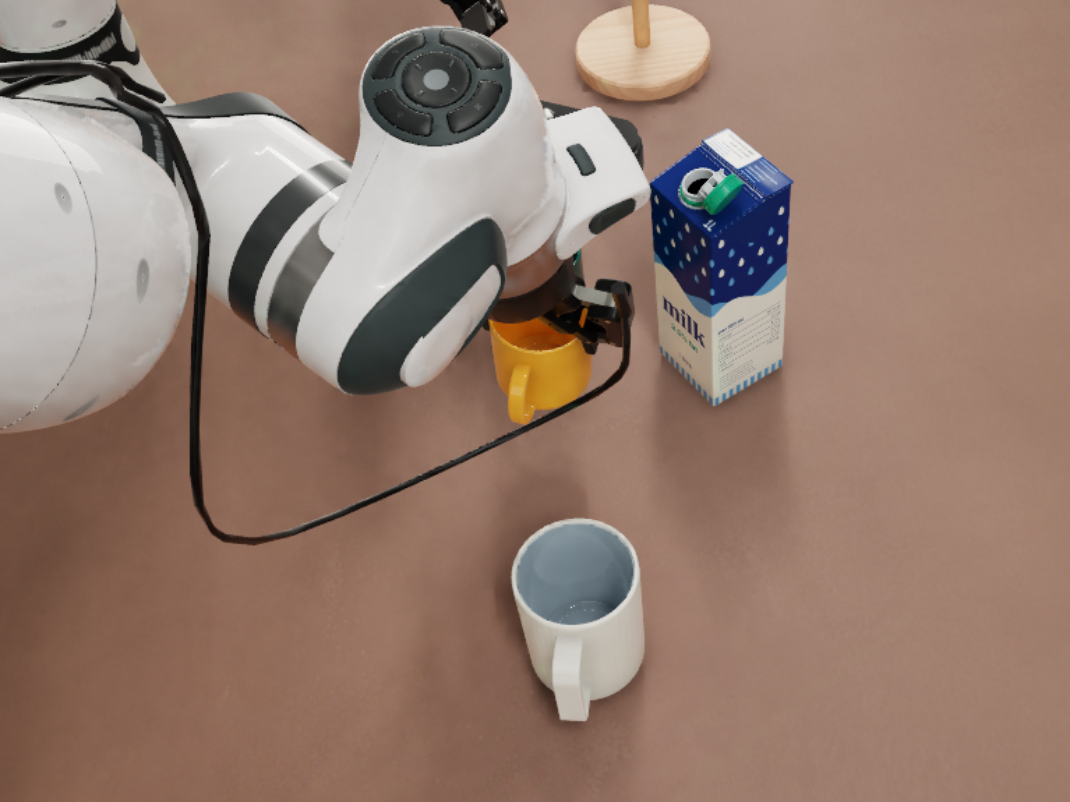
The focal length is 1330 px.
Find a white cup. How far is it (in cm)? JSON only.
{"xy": [586, 660], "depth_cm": 85.2}
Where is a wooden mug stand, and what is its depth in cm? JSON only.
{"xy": [622, 60], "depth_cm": 131.8}
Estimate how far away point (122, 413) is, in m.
1.091
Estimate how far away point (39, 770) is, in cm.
89.2
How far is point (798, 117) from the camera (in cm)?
127.7
